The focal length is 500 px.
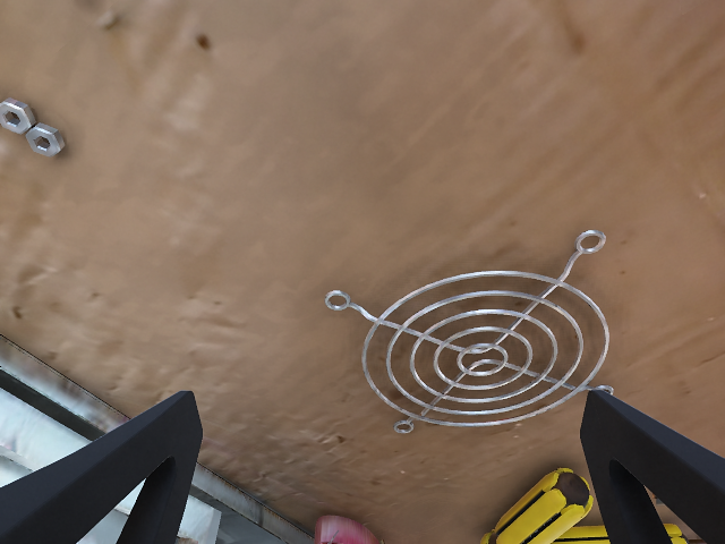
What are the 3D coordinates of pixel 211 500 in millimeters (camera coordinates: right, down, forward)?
(-72, 109, 237)

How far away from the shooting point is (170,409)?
0.103m

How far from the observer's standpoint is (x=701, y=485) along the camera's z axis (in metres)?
0.072

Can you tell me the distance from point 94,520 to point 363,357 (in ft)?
0.310

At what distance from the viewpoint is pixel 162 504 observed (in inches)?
3.99

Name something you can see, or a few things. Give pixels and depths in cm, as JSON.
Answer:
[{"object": "wire fan guard", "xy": [485, 347], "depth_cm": 15.8}, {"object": "small nut", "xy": [15, 126], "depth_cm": 11.6}]

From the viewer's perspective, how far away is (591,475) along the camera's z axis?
0.109 metres

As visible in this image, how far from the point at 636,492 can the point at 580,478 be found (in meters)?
0.124

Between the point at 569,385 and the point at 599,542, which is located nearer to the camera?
the point at 569,385

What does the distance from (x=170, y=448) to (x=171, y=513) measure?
0.046 ft

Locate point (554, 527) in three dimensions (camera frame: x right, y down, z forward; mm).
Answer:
(80, 106, 207)

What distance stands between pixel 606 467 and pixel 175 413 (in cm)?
9.0

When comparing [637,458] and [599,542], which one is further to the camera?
[599,542]

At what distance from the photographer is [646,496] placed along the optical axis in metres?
0.097

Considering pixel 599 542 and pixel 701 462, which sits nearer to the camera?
pixel 701 462

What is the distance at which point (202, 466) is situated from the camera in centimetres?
21.9

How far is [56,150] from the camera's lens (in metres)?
0.120

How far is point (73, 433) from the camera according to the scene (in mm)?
185
